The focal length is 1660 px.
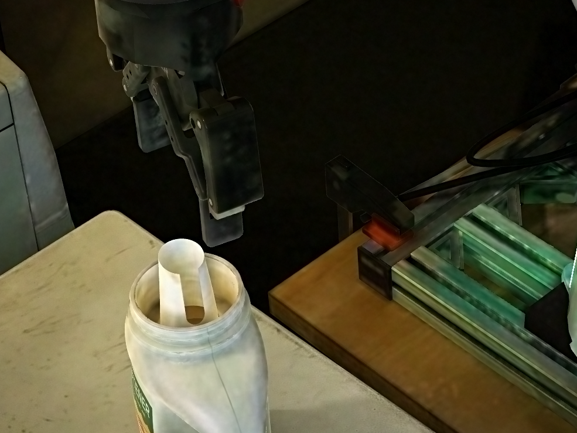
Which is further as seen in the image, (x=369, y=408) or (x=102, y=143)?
(x=102, y=143)

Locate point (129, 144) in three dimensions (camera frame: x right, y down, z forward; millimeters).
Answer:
(-272, -124, 2845)

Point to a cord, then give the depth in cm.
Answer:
[442, 187], 146.7 cm

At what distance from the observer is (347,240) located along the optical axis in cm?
150.0

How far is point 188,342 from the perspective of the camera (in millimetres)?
965

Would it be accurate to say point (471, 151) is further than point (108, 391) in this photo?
Yes

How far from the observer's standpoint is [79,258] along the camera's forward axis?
127.8 cm

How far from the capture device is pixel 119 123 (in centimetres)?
288.9

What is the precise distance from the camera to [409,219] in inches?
56.28

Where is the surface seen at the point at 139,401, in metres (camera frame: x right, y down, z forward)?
(-0.092, 0.114, 1.025)

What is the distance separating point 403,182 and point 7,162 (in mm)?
1455

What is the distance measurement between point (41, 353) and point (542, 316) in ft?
1.33

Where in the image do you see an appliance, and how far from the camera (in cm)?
[48,173], 139.0 cm

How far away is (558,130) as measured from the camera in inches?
61.00

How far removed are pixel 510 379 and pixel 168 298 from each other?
1.544 ft

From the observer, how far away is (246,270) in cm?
260.3

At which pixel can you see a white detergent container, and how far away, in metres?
(211,319), 0.988 metres

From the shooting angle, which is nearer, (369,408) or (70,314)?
(369,408)

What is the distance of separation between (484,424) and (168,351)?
44.2cm

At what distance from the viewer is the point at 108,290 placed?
1.25 meters
